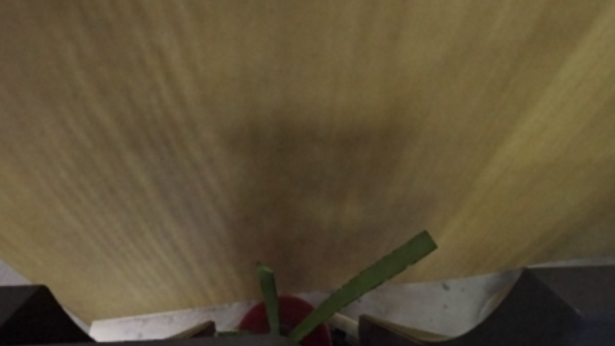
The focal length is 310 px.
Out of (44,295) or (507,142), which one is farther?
(507,142)

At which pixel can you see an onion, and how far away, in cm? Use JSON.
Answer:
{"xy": [300, 311], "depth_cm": 15.4}

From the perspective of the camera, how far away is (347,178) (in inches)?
4.81

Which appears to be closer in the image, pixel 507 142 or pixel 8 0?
pixel 8 0

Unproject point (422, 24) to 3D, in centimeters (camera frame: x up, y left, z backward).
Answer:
(3.8, -2.9, -8.2)

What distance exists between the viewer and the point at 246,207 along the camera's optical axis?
125 millimetres

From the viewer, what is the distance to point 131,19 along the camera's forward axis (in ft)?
0.224

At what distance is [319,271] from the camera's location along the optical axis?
180 mm

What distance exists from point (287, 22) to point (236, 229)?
88 millimetres

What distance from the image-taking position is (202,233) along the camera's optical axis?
132mm

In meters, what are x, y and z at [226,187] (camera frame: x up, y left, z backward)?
(-0.005, 0.030, -0.114)

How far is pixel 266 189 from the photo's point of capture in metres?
0.119

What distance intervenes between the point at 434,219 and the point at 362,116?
0.080 m

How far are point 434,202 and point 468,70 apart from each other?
66 mm

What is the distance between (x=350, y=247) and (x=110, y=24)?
0.449 ft

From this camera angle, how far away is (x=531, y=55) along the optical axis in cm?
9.3

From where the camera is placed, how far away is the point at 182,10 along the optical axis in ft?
0.227

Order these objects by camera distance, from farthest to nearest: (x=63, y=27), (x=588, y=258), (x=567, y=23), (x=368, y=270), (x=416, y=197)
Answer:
(x=588, y=258), (x=416, y=197), (x=368, y=270), (x=567, y=23), (x=63, y=27)
